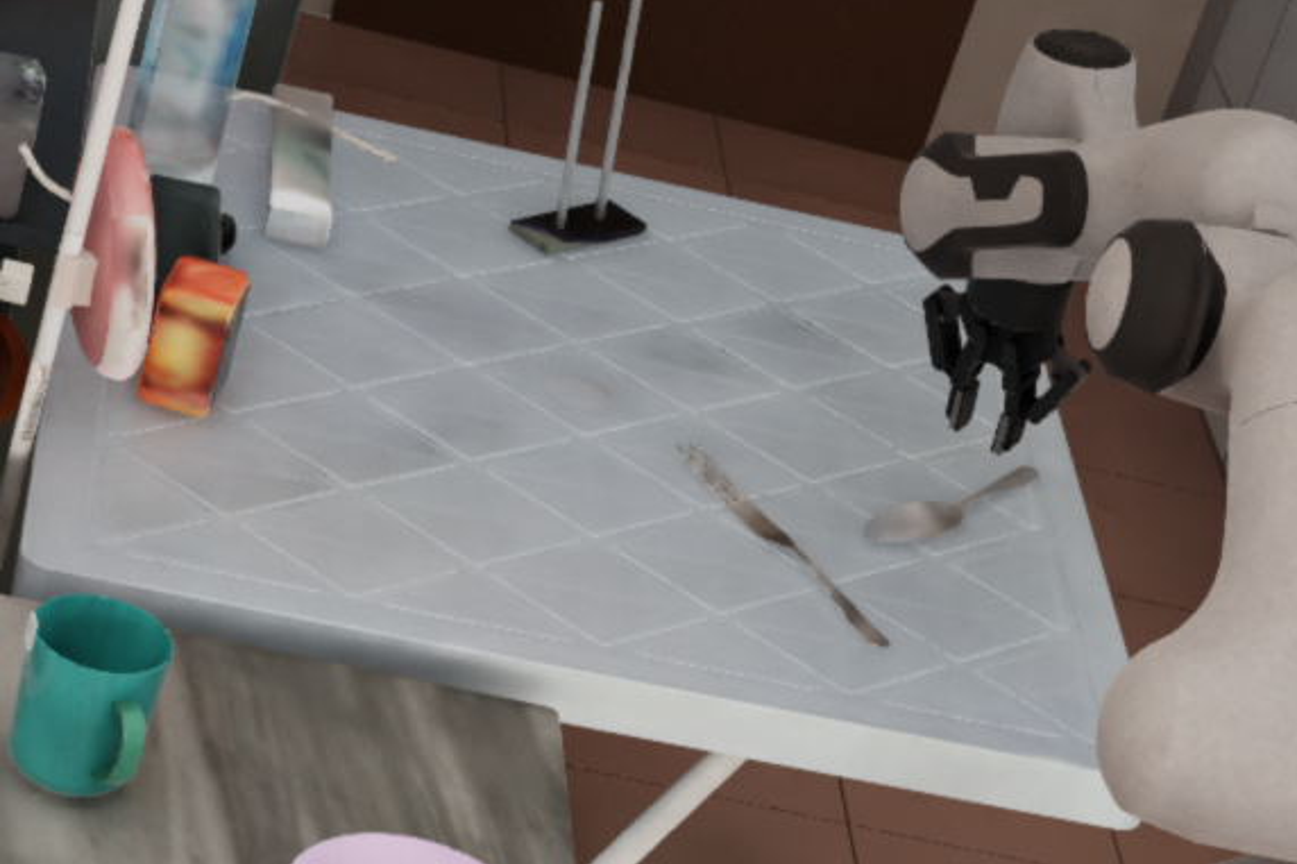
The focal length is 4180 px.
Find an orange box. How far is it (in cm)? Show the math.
Location: (182, 318)
Edges: (176, 410), (212, 261)
Size in pixels = sqrt((212 - 176)^2 + (410 - 261)^2) = 153 px
Actual size: about 10.8 cm
Distance from the camera = focal length * actual size / size in pixels = 4180 * 10.8 / 153 = 295.1 cm
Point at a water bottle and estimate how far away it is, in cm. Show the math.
Location: (187, 100)
Edges: (150, 31), (242, 54)
Size in pixels = sqrt((242 - 150)^2 + (54 - 31)^2) = 95 px
Actual size: about 7.2 cm
Distance from the camera = focal length * actual size / size in pixels = 4180 * 7.2 / 95 = 316.8 cm
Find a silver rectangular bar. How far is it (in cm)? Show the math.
Location: (298, 207)
Edges: (265, 164), (330, 166)
Size in pixels = sqrt((330 - 265)^2 + (166 - 164)^2) = 65 px
Actual size: about 5.2 cm
Distance from the camera = focal length * actual size / size in pixels = 4180 * 5.2 / 65 = 334.4 cm
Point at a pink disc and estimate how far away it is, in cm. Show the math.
Location: (107, 334)
Edges: (92, 366), (131, 131)
Size in pixels = sqrt((131 - 92)^2 + (366 - 131)^2) = 238 px
Actual size: about 16.2 cm
Distance from the camera = focal length * actual size / size in pixels = 4180 * 16.2 / 238 = 284.5 cm
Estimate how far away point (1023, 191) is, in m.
2.673
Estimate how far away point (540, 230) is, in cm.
333.3
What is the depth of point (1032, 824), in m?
4.291
